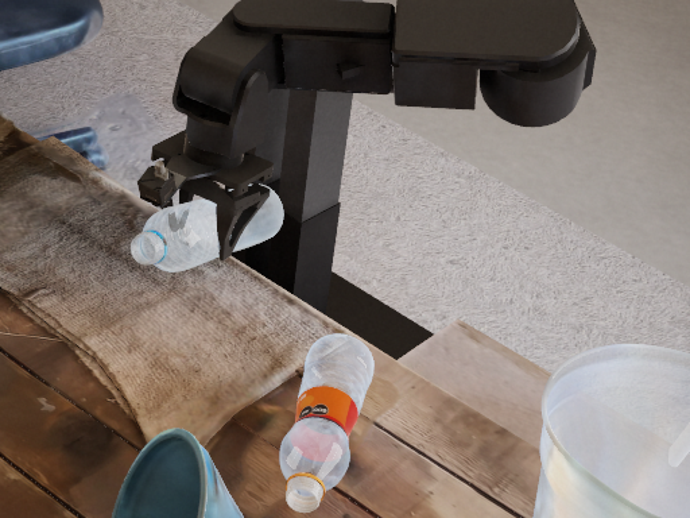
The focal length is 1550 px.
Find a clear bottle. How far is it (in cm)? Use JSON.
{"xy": [181, 244], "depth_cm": 144.3}
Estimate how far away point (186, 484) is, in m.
1.30
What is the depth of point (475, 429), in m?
1.49
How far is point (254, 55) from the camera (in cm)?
141.4
